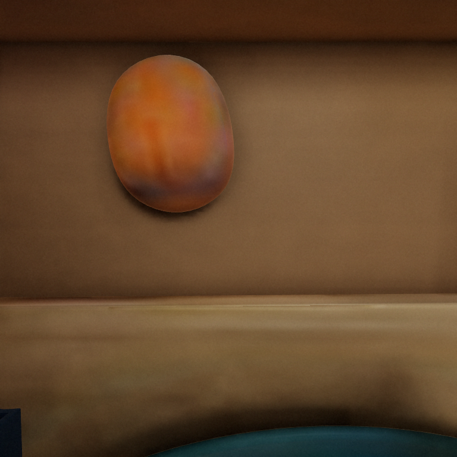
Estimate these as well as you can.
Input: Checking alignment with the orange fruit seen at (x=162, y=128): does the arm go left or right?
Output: left
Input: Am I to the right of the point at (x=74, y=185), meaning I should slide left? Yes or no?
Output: yes
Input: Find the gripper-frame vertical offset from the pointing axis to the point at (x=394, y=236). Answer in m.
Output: 0.013 m up
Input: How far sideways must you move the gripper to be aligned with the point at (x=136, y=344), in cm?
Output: 3.2 cm left
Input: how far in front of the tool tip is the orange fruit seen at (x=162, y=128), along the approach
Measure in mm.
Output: around 82 mm
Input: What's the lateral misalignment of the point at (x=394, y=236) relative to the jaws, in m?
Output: 0.089 m right
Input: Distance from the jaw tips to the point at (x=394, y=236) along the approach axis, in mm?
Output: around 132 mm
